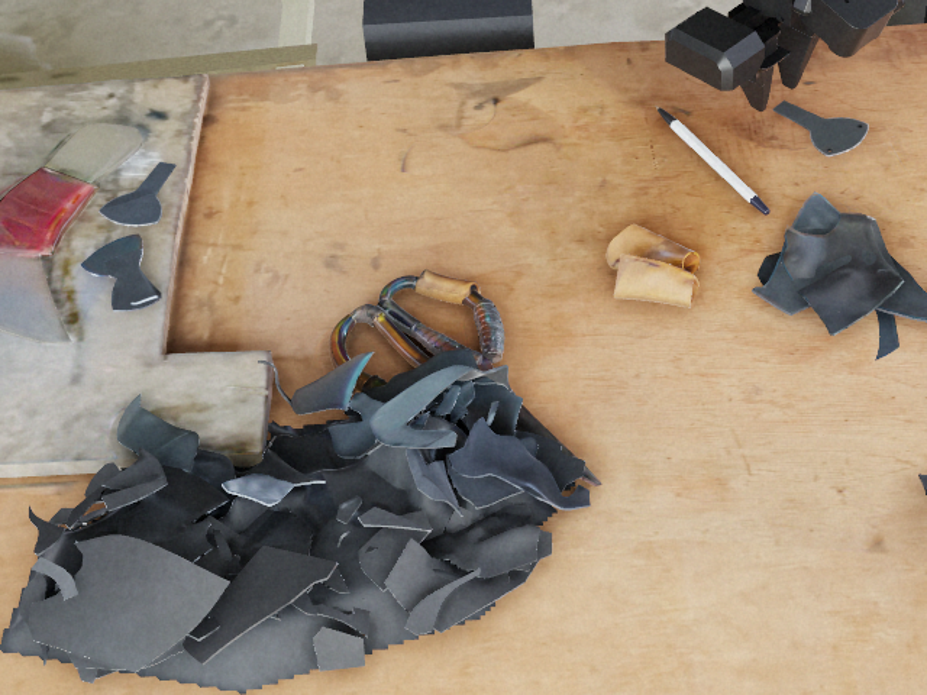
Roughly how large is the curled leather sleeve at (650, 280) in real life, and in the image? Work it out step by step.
Real size ≈ 5.7 cm
Endpoints: (617, 275), (697, 288)
Apparent size = √((697 - 617)² + (288 - 275)²) = 81 px
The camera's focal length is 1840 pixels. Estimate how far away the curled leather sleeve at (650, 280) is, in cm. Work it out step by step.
Depth = focal length · real size / apparent size = 1840 · 5.7 / 81 = 129.5 cm
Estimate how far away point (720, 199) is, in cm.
132.8
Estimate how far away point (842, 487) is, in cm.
113.3
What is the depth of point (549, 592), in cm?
109.2
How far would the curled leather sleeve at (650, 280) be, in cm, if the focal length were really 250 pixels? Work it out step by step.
Depth = focal length · real size / apparent size = 250 · 5.7 / 81 = 17.6 cm
